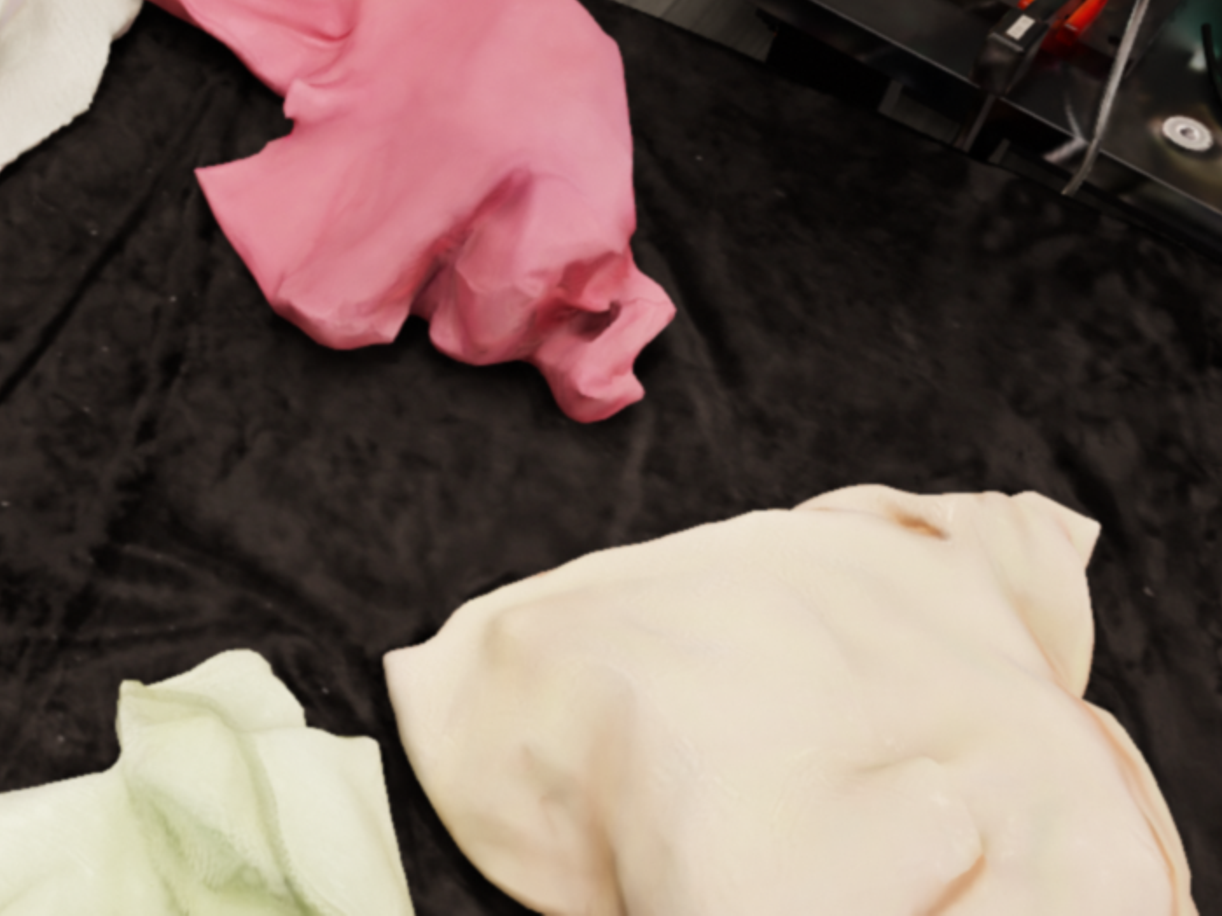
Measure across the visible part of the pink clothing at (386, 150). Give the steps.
True span ≈ 17.0 cm
Opposite edges: (206, 198), (625, 87)
Span in pixels = √((625 − 206)² + (198 − 87)²) = 433 px
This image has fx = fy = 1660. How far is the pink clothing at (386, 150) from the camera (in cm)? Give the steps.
Distance from the camera = focal length × true span ÷ span in pixels = 1660 × 17.0 ÷ 433 = 65.2 cm
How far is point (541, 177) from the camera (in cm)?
58.6
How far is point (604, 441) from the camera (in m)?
0.61
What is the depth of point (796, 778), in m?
0.45
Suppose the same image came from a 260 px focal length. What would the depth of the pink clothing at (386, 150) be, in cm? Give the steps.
Distance from the camera = focal length × true span ÷ span in pixels = 260 × 17.0 ÷ 433 = 10.2 cm
